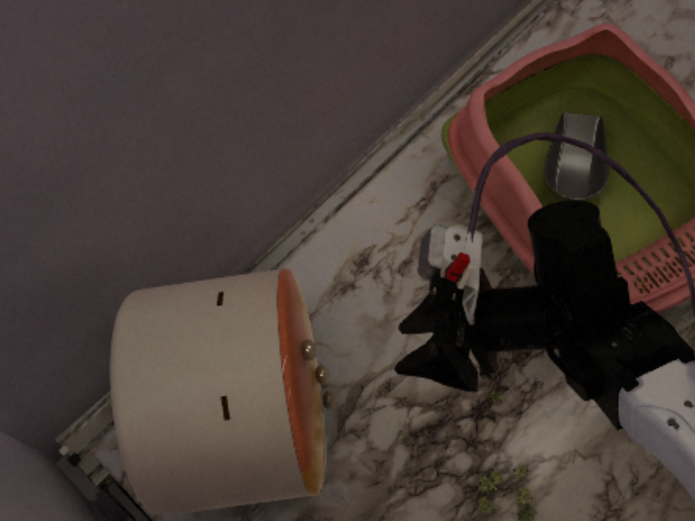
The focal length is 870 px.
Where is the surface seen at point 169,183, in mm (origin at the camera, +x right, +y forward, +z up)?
(-193, 946, 84)

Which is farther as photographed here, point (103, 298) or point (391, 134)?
point (391, 134)

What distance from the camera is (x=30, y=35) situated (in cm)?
70.4

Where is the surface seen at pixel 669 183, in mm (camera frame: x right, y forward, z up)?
(421, 1140, 101)

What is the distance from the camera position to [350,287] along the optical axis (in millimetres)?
1123

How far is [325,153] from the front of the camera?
1.15 metres

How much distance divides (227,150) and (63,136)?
0.751 feet

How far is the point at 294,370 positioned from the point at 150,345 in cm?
14.2

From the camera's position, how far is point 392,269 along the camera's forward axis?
44.46 inches

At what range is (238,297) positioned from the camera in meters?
0.86

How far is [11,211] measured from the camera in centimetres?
80.3

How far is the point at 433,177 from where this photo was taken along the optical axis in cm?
118.7

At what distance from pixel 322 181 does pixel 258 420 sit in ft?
1.51

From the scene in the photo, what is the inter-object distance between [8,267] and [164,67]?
24.5cm

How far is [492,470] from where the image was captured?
3.232 ft

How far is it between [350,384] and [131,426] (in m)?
0.32

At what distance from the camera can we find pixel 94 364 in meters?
1.05

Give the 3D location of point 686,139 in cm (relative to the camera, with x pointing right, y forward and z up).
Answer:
(42.8, 110.0, 15.3)

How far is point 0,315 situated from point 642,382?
24.26 inches
